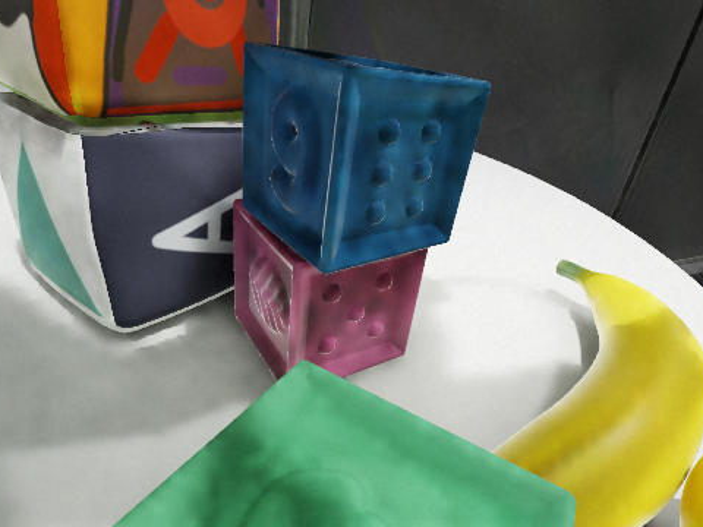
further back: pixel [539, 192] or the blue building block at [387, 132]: Pixel [539, 192].
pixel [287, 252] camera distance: 12.8 cm.
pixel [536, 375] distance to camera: 17.5 cm.
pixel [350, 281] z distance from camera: 14.3 cm.
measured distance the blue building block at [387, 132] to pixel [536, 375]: 12.5 cm.
